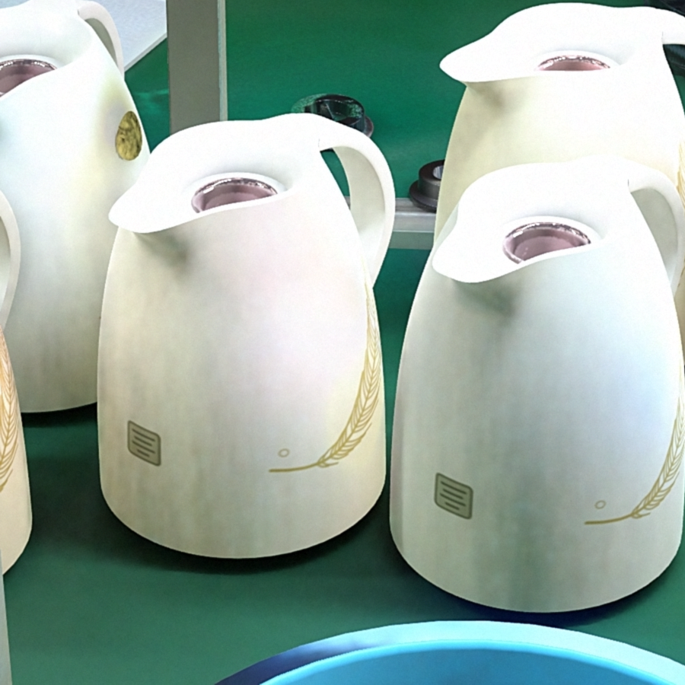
Q1. width check, the white kettle located at (246, 214) vs 1 ft: is it wider
(yes/no)
A1. No.

Q2. What's the physical length of the white kettle located at (246, 214), in feet?
A2. Approximately 0.7 ft.

Q3. How far does the white kettle located at (246, 214) lie from the point of view of this shot, in feet?
A3. Approximately 4.3 ft.

